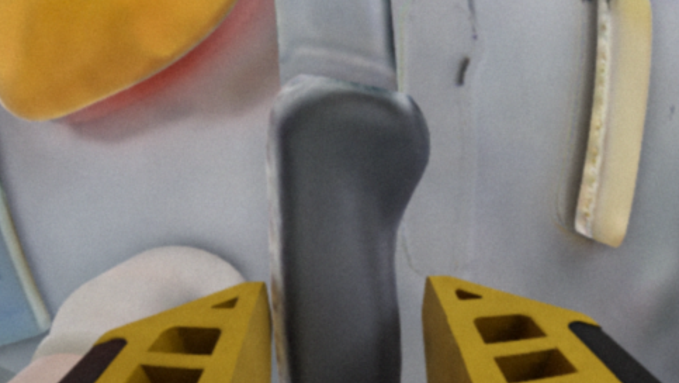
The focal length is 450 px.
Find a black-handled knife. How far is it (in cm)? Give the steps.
Location: (326, 341)
Opposite edges: (266, 140), (431, 140)
Apparent size = 431 - 266 = 165 px
Real size ~ 3.3 cm
Depth = focal length * real size / apparent size = 450 * 3.3 / 165 = 9.0 cm
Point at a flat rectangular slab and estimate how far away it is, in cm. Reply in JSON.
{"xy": [6, 296], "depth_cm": 20.5}
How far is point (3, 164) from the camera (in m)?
0.207
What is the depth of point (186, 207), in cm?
20.9
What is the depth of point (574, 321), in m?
0.065
